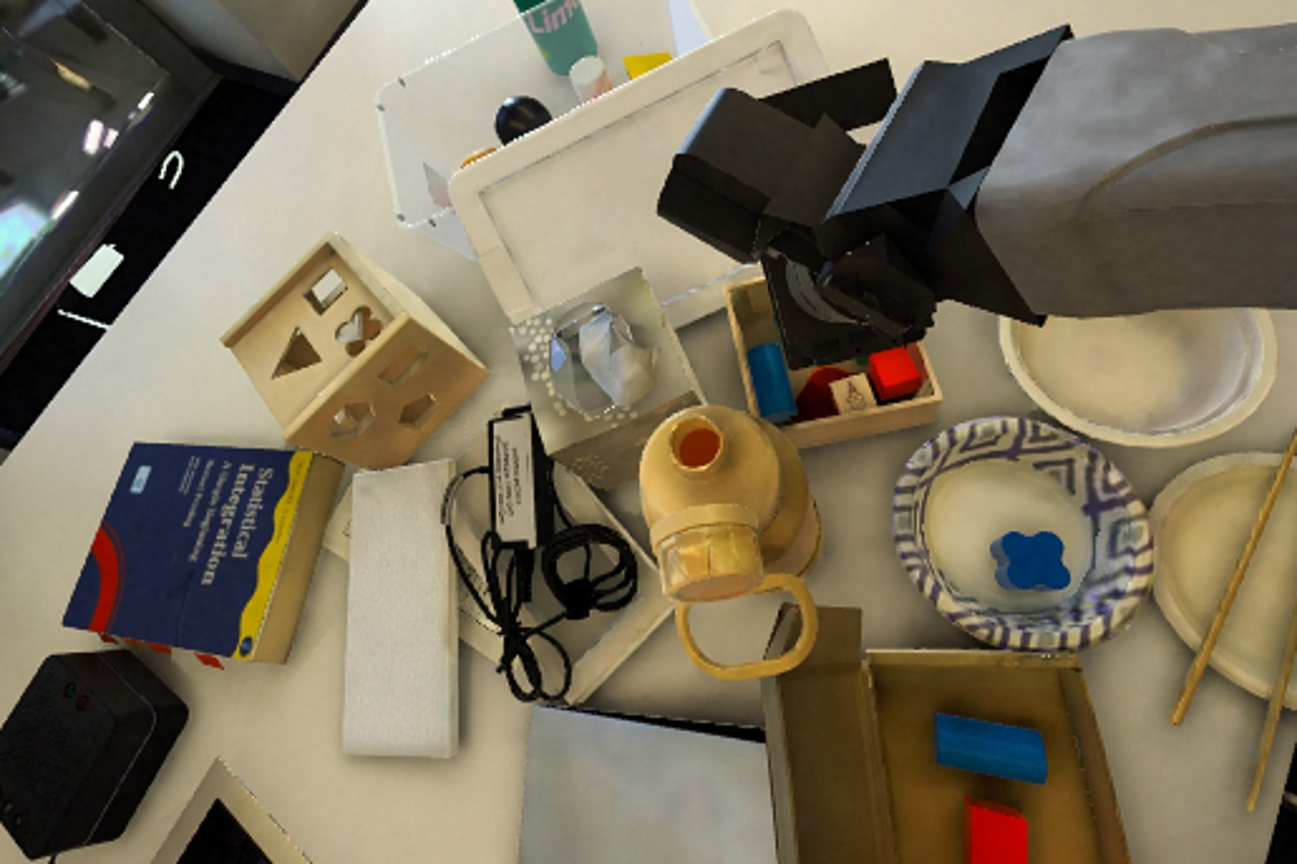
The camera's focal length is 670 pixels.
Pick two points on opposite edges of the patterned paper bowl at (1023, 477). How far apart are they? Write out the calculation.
Physical span ≈ 15.0 cm
Opposite edges: (1023, 418), (1023, 651)
Span in the image = 651 − 418 = 233 px
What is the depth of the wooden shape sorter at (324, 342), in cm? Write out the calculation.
Physical span ≈ 19.6 cm
Opposite edges: (269, 287), (425, 442)
Span in the image = √((425 − 269)² + (442 − 287)²) = 220 px
Depth = focal length × physical span / span in the image = 670 × 19.6 / 220 = 59.7 cm
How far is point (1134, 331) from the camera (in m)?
0.50
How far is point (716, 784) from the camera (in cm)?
42.1
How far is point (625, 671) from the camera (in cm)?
52.1
